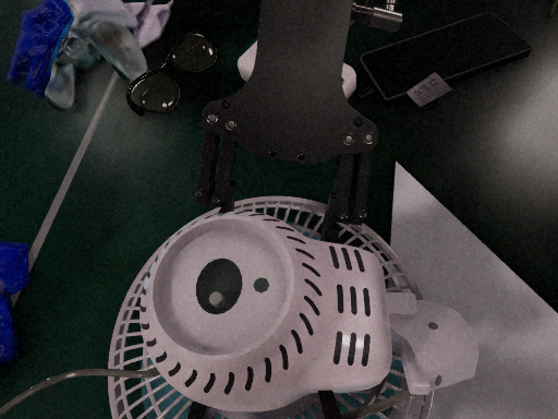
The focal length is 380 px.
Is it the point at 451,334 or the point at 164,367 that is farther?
the point at 451,334

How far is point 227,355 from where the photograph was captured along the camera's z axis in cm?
13.2

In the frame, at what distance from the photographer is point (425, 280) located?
29.3cm

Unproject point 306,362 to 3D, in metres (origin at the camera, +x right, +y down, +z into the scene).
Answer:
(0.011, 0.060, 0.147)

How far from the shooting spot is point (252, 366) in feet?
0.44

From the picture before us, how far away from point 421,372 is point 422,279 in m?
0.13

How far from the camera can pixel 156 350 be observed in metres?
0.15

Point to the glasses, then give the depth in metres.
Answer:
(159, 86), 0.443 metres

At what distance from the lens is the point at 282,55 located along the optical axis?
0.593 feet

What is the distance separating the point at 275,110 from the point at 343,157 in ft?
0.14

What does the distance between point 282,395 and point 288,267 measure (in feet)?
0.18

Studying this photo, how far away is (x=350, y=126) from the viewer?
19.0cm

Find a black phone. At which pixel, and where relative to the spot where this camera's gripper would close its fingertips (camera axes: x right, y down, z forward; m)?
(443, 47), offset (0.185, -0.272, 0.224)

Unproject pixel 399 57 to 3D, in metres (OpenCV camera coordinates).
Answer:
(0.131, -0.165, 0.410)

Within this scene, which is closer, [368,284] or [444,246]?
[368,284]

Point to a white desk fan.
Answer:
(288, 302)

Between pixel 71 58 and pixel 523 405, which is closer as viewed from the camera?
pixel 523 405

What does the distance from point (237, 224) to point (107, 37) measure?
0.45 metres

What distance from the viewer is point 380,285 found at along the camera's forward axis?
0.572ft

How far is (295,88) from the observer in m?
0.18
